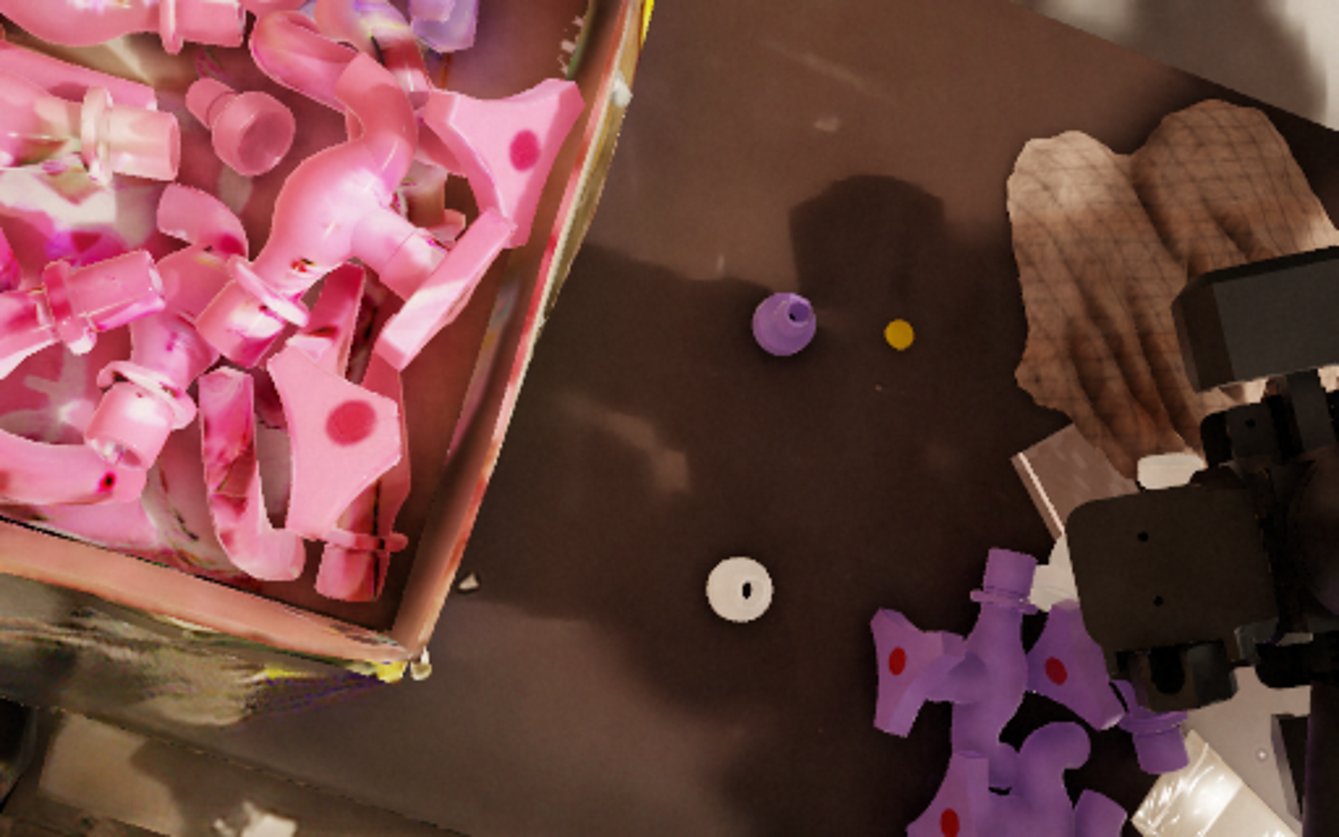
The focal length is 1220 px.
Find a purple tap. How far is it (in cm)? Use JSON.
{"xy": [927, 673], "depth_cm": 45.0}
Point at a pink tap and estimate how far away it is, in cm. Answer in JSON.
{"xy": [118, 289], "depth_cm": 32.1}
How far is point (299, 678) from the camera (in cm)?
45.6
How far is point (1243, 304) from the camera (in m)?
0.400
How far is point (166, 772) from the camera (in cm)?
44.3
